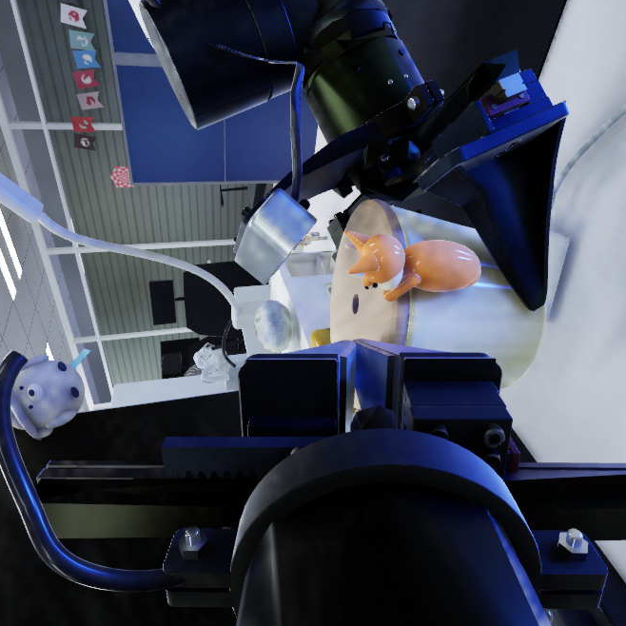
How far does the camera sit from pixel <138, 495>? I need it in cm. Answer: ~11.9 cm.
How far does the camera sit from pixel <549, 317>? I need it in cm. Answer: ~34.8 cm.
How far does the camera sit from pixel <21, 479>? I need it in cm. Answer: ~9.4 cm.
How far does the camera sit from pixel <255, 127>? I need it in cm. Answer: ~177.6 cm.
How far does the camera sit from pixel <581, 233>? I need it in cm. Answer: ~31.2 cm.
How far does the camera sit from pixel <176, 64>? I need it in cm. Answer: ~21.4 cm.
